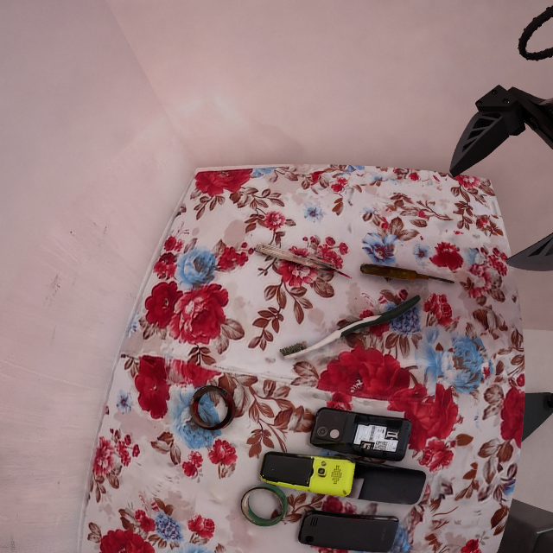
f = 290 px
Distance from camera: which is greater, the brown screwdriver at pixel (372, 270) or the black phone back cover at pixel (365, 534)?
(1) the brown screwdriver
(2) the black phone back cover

(1) the brown screwdriver

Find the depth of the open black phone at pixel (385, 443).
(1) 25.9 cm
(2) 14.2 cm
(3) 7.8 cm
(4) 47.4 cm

(1) 25.9 cm

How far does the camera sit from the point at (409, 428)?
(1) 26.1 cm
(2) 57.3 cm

(1) 26.1 cm

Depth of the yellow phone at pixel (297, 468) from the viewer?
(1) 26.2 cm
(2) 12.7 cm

(1) 26.2 cm

